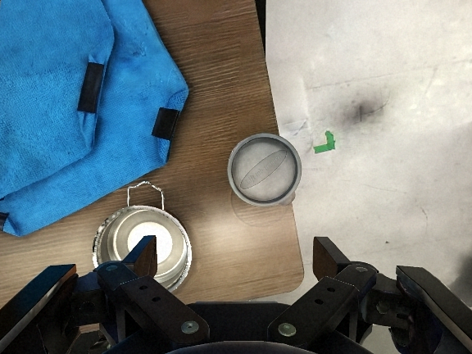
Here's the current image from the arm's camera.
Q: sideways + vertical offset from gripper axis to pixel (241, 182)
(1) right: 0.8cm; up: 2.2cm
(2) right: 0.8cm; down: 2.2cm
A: 1
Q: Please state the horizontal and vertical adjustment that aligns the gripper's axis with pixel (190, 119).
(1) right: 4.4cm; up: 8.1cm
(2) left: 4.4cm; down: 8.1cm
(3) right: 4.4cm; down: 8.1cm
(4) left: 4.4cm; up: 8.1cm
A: 4
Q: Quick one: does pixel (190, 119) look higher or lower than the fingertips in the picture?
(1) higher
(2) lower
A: 1
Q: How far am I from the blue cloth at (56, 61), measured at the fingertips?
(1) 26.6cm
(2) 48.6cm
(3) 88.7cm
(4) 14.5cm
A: 1
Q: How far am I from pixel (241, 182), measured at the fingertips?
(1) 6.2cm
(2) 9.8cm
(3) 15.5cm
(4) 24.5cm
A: 2
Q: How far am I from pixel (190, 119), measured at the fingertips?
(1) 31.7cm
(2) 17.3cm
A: 2
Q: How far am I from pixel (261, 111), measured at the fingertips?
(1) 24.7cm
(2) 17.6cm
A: 2
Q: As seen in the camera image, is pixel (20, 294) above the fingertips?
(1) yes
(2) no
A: 2
